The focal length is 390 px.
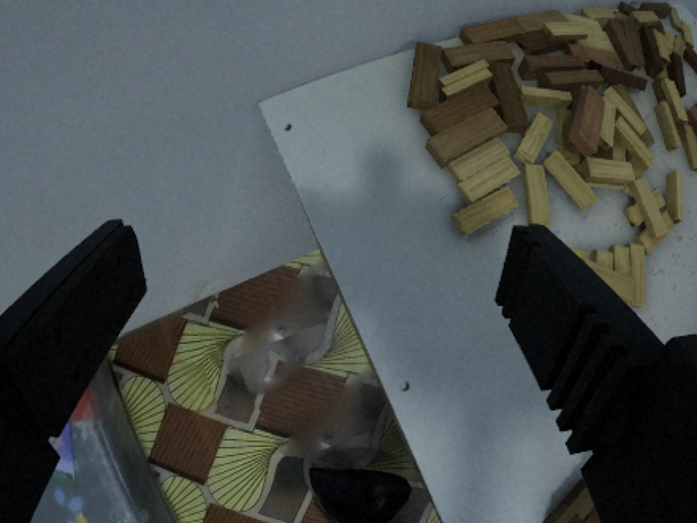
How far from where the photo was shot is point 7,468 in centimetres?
2.9

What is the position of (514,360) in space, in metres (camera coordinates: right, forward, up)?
(0.118, 0.257, -0.070)

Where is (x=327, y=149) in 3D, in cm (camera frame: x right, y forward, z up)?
(-1.6, 29.1, 8.5)

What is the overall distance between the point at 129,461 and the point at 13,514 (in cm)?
82.8

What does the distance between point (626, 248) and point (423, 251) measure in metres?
0.174

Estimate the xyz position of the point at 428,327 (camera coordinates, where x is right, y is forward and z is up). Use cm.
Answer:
(5.5, 26.2, -4.5)

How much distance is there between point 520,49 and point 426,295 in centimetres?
25.7

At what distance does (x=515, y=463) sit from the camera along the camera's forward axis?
24.0 cm

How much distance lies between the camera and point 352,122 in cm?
29.6

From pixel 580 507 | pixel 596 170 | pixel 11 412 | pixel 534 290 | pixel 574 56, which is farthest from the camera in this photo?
pixel 574 56

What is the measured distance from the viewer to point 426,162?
28.9 centimetres

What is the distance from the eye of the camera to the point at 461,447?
0.800 ft

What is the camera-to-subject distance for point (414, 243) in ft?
0.902

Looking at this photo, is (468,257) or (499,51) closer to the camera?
(468,257)

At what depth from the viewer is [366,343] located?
0.260 metres

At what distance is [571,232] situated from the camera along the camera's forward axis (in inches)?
10.91

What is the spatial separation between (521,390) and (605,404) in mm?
246

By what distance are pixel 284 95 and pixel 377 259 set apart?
15.6 centimetres

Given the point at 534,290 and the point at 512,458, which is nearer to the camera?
the point at 534,290

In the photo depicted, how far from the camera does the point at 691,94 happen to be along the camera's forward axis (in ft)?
1.036

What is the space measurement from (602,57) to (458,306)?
0.984ft

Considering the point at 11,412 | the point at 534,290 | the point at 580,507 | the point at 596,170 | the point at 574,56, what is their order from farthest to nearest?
1. the point at 574,56
2. the point at 596,170
3. the point at 580,507
4. the point at 534,290
5. the point at 11,412

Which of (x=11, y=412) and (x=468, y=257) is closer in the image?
(x=11, y=412)
